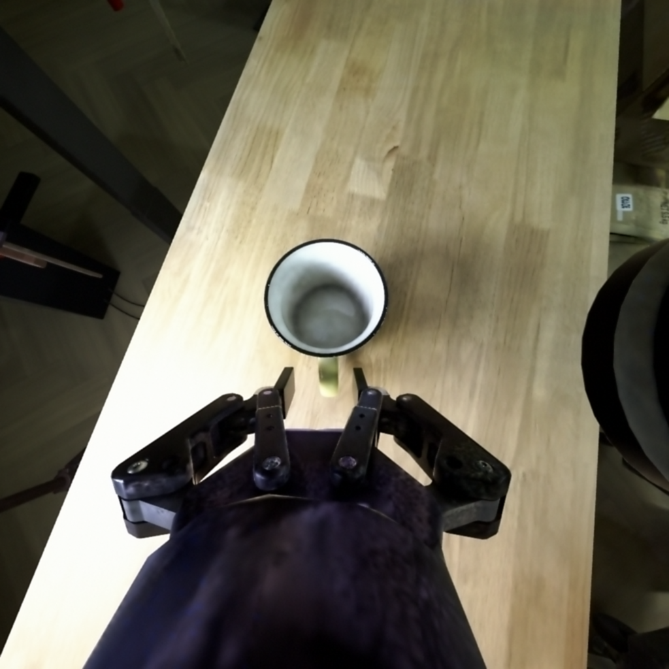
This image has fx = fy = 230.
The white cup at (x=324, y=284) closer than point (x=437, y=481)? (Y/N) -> N.
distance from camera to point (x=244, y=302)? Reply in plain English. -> Approximately 27 centimeters.
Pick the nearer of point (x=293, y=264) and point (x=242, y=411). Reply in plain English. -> point (x=242, y=411)
